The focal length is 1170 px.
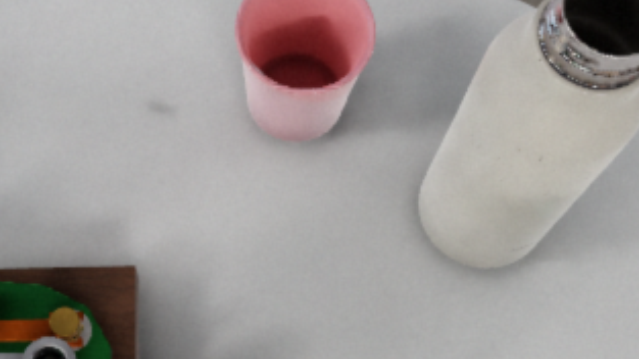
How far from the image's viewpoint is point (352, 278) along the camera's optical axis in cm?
61.0

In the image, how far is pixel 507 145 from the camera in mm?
474

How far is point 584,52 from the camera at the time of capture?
0.414m

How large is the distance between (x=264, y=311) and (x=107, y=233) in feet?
0.303

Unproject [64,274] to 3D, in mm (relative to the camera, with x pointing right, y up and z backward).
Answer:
(-126, -47, -569)

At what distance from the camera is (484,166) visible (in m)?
0.503

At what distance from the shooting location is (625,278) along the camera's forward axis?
2.039 ft

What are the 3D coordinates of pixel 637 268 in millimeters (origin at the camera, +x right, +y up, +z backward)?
(165, -46, -624)

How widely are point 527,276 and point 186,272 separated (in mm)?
177

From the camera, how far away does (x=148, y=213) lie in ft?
2.011

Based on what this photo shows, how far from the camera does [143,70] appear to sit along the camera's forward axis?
64.0 centimetres

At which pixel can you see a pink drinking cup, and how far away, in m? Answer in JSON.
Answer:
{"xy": [301, 70], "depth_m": 0.644}

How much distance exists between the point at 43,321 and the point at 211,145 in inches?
5.45

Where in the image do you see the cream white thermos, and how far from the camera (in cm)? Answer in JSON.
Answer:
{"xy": [480, 184], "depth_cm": 51.9}

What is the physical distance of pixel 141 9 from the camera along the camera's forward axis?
2.141 feet
